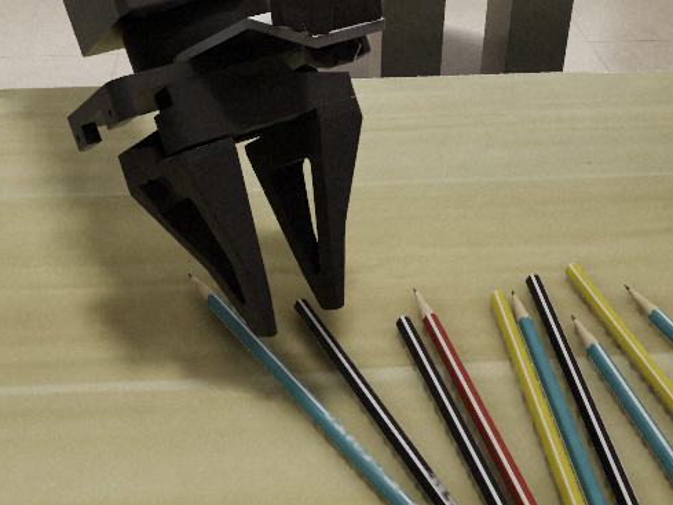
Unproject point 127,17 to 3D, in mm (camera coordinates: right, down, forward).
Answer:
(-70, -79, 324)

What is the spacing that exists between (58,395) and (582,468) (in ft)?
0.67

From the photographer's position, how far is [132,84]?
31.3 cm

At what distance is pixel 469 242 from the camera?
0.47m

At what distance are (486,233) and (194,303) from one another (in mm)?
148

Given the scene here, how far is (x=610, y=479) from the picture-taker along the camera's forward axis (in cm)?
34.2

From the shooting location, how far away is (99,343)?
0.41 meters

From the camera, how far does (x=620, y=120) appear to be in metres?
0.57

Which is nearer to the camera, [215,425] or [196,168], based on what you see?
[196,168]

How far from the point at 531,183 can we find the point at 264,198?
0.14m

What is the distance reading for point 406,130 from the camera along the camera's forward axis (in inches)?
22.11

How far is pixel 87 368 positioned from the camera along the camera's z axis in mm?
395

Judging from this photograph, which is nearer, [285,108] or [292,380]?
[285,108]

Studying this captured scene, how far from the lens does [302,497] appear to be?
0.34m

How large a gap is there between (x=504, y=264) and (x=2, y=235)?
0.798 feet

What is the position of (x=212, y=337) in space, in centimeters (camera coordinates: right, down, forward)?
(-5.3, 3.6, 41.1)

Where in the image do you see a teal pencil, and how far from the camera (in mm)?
(215, 304), 419 mm

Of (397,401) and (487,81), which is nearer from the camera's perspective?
(397,401)
